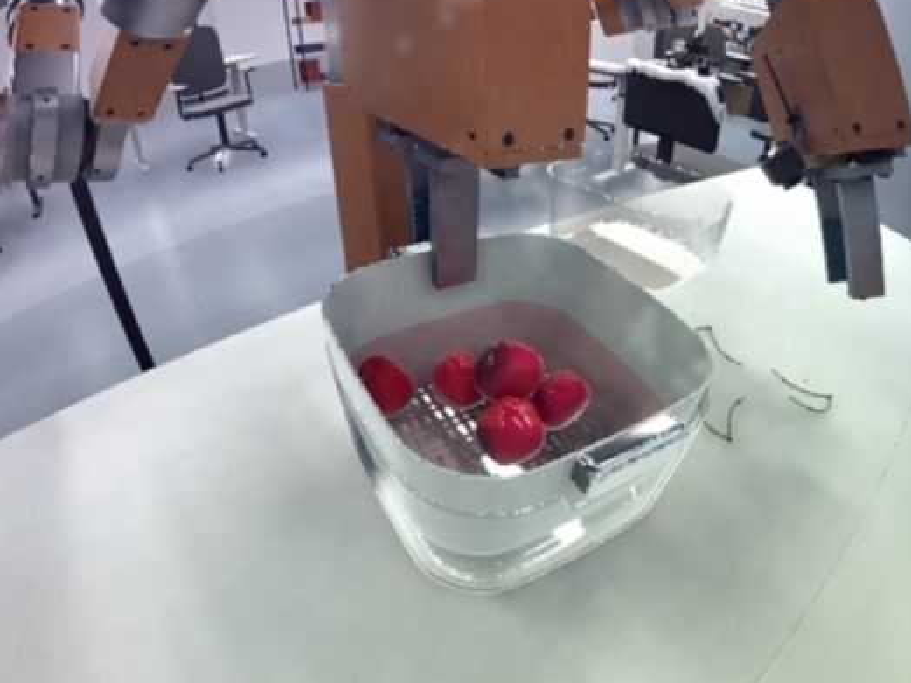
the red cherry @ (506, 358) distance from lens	0.232 meters.
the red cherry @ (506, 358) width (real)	0.033 meters.
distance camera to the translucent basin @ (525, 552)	0.192 meters.
